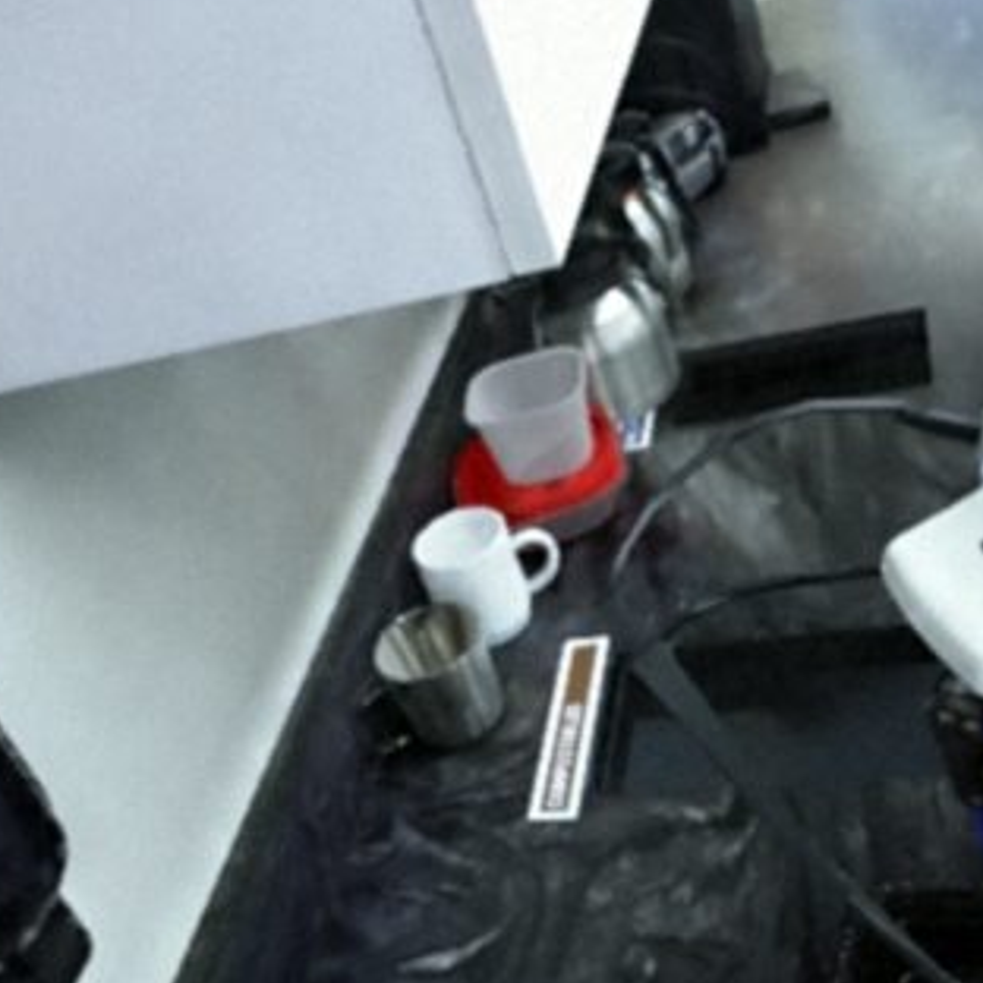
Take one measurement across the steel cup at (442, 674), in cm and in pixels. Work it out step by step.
Actual size ≈ 9.8 cm
Edge pixels: (362, 697), (491, 661)
Apparent size = √((491 - 362)² + (697 - 661)²) = 134 px
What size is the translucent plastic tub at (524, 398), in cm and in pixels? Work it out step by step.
Actual size ≈ 8.9 cm
Edge pixels: (482, 431), (585, 405)
Apparent size = √((585 - 482)² + (431 - 405)²) = 106 px
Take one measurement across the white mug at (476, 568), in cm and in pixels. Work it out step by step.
Actual size ≈ 10.2 cm
Edge pixels: (419, 536), (529, 598)
Apparent size = √((529 - 419)² + (598 - 536)²) = 126 px
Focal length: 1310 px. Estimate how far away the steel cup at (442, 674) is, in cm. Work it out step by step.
Distance from the camera = focal length × actual size / apparent size = 1310 × 9.8 / 134 = 95.8 cm
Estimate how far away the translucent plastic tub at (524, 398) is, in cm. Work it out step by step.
Distance from the camera = focal length × actual size / apparent size = 1310 × 8.9 / 106 = 110.0 cm
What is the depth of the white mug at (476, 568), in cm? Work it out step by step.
Distance from the camera = focal length × actual size / apparent size = 1310 × 10.2 / 126 = 106.0 cm
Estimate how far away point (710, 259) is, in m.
1.47
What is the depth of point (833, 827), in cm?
81.3
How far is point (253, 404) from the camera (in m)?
0.94
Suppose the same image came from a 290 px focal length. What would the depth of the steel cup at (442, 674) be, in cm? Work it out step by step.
Distance from the camera = focal length × actual size / apparent size = 290 × 9.8 / 134 = 21.2 cm
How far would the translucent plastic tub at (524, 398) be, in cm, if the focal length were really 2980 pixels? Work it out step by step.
Distance from the camera = focal length × actual size / apparent size = 2980 × 8.9 / 106 = 250.2 cm
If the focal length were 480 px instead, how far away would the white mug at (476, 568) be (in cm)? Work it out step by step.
Distance from the camera = focal length × actual size / apparent size = 480 × 10.2 / 126 = 38.9 cm
